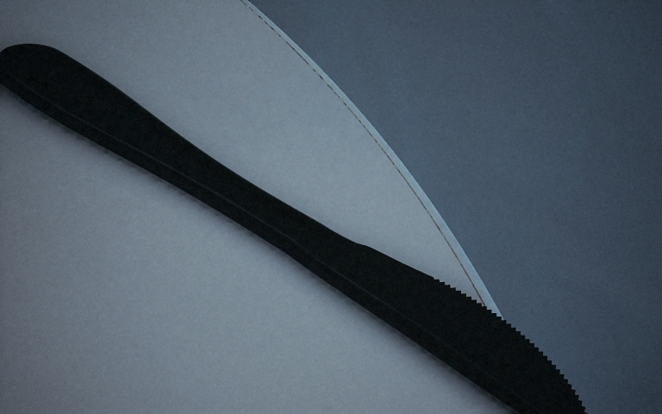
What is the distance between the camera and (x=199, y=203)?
1.314ft

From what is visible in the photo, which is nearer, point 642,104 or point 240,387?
point 240,387

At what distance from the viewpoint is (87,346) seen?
362 millimetres

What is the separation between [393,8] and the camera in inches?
30.95

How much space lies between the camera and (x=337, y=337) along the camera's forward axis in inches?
14.42

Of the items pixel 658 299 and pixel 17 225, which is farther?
pixel 658 299

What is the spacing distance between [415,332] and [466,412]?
0.021 m

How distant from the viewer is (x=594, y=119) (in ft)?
2.421

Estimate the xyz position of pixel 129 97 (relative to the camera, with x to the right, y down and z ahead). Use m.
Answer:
(-0.050, -0.027, 0.426)

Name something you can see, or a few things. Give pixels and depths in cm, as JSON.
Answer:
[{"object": "black plastic table knife", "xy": [351, 268], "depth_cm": 37.8}]

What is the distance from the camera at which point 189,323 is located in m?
0.368

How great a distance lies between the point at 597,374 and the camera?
81.3 centimetres

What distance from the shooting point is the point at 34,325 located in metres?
0.366

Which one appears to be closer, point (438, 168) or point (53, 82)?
point (53, 82)

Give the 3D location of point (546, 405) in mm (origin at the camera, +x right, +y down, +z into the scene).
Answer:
(43, 40, 345)

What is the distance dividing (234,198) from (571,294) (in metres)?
0.425

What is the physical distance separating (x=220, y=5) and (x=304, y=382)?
14.8 centimetres

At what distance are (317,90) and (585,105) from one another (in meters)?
0.319
